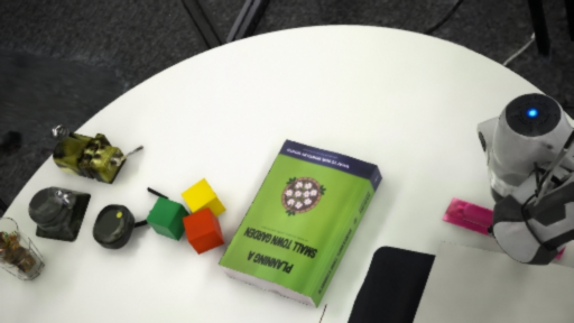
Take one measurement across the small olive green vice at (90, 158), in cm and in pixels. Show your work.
Real span ≈ 8.3 cm
Edges: (86, 176), (98, 133)
Span in the image = √((98 - 86)² + (176 - 133)²) = 45 px
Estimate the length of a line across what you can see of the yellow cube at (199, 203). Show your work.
Real span ≈ 5.1 cm
Edges: (190, 210), (215, 194)
Span in the image = √((215 - 190)² + (210 - 194)²) = 30 px
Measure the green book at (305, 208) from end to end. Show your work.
Real span ≈ 25.9 cm
Edges: (265, 290), (334, 152)
Span in the image = √((334 - 265)² + (290 - 152)²) = 154 px
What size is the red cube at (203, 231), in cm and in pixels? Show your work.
Real span ≈ 6.6 cm
Edges: (196, 213), (210, 248)
Span in the image = √((210 - 196)² + (248 - 213)²) = 38 px
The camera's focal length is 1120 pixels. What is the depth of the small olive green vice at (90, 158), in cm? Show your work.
Depth = focal length × real span / span in the image = 1120 × 8.3 / 45 = 206.6 cm
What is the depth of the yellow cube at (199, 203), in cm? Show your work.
Depth = focal length × real span / span in the image = 1120 × 5.1 / 30 = 190.4 cm
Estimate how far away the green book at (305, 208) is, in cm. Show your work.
Depth = focal length × real span / span in the image = 1120 × 25.9 / 154 = 188.4 cm
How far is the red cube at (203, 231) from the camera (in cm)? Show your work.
Depth = focal length × real span / span in the image = 1120 × 6.6 / 38 = 194.5 cm
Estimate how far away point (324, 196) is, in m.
1.845
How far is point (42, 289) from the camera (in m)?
1.982
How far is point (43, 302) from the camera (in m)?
1.967
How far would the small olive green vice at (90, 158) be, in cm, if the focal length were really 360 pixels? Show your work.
Depth = focal length × real span / span in the image = 360 × 8.3 / 45 = 66.4 cm
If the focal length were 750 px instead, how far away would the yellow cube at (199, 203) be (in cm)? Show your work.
Depth = focal length × real span / span in the image = 750 × 5.1 / 30 = 127.5 cm
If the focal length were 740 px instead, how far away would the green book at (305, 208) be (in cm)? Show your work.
Depth = focal length × real span / span in the image = 740 × 25.9 / 154 = 124.5 cm
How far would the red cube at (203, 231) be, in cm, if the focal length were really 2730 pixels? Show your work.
Depth = focal length × real span / span in the image = 2730 × 6.6 / 38 = 474.2 cm
